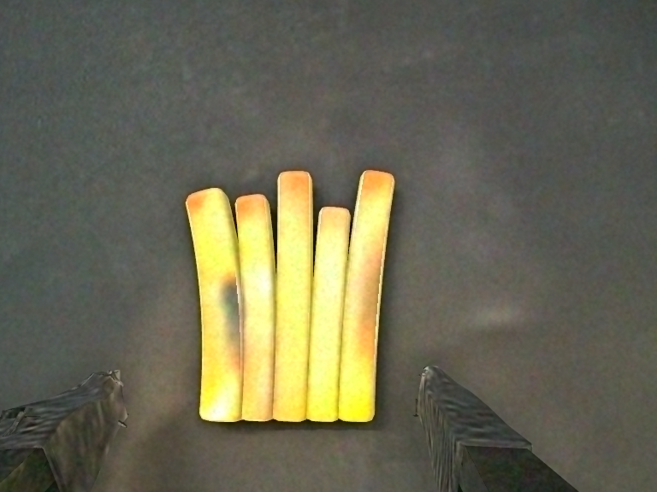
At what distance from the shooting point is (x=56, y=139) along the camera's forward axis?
6.16 inches

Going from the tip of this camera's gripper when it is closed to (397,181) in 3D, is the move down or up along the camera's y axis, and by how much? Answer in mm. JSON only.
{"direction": "up", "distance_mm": 50}

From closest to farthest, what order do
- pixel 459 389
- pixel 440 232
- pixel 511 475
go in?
pixel 511 475
pixel 459 389
pixel 440 232

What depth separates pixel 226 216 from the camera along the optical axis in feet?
0.452

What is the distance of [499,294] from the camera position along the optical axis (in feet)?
0.471

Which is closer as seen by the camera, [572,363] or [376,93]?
[572,363]

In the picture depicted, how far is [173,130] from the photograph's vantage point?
0.515 feet

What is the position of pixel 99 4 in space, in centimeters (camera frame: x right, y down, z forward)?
(-7.4, -7.8, 16.8)

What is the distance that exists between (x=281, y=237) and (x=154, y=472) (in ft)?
0.225

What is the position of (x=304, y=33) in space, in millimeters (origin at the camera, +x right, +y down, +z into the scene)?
(-7, -68, 165)

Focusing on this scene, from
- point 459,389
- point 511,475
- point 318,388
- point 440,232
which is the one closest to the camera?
point 511,475

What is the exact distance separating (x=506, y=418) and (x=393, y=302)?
0.137 ft

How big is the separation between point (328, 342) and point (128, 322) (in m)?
0.056

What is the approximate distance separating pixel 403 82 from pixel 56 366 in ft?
0.422

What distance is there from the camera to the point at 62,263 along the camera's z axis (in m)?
0.147

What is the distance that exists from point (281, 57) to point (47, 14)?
0.078m

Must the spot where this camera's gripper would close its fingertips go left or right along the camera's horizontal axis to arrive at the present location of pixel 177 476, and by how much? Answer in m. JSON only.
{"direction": "left", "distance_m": 0.025}

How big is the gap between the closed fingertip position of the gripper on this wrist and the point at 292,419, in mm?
14

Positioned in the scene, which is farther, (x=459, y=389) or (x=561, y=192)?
(x=561, y=192)

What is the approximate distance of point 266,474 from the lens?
13.3cm

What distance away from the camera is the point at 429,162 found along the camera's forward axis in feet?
0.504

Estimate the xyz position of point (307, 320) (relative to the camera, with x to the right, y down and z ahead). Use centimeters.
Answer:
(-0.5, 1.9, 13.3)

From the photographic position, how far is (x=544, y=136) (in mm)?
155

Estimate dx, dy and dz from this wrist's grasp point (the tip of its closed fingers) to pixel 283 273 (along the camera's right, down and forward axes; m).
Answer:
(0.001, -0.024, 0.015)

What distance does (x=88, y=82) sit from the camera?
0.161 metres

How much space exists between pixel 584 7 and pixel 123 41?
0.485 ft
